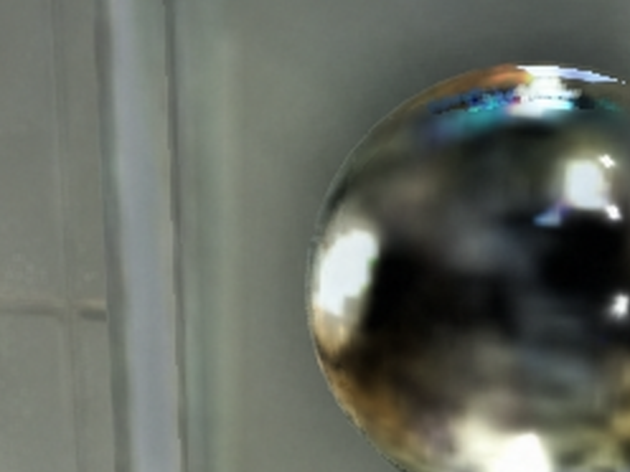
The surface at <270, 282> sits 12 centimetres from the camera.
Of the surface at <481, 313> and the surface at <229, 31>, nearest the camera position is the surface at <481, 313>.
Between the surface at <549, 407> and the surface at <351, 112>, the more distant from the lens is the surface at <351, 112>.
